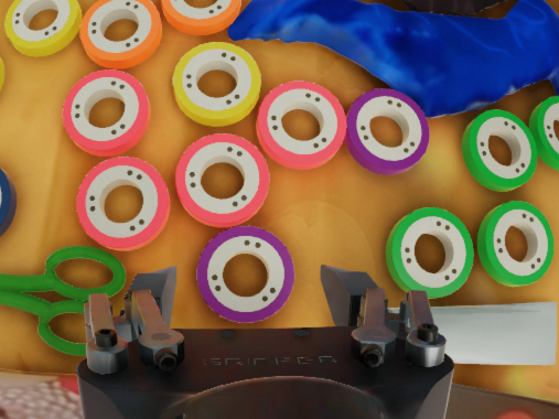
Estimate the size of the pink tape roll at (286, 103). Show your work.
True span ~ 5.3 cm
Opposite edges: (256, 125), (346, 125)
Span in pixels = 346 - 256 = 90 px
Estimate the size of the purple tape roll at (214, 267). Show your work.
True span ~ 5.2 cm
Opposite edges: (197, 274), (294, 274)
Span in pixels = 294 - 197 = 97 px
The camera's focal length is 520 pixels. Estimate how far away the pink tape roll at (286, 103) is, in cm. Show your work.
Distance = focal length * true span / span in pixels = 520 * 5.3 / 90 = 30.6 cm
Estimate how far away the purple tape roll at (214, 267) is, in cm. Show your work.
Distance = focal length * true span / span in pixels = 520 * 5.2 / 97 = 27.9 cm
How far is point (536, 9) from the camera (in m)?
0.322
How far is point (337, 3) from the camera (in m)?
0.315
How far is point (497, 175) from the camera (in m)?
0.293
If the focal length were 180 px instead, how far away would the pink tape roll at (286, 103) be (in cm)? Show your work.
Distance = focal length * true span / span in pixels = 180 * 5.3 / 90 = 10.6 cm
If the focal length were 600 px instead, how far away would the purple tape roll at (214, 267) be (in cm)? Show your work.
Distance = focal length * true span / span in pixels = 600 * 5.2 / 97 = 32.2 cm
